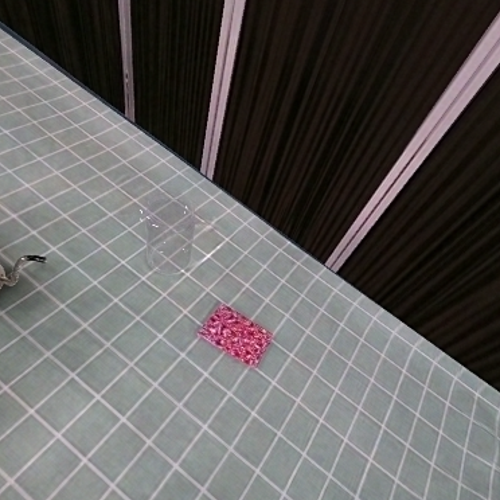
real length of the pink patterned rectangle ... 90 millimeters.
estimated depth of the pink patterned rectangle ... 474 millimeters.
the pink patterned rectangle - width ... 58 millimeters.
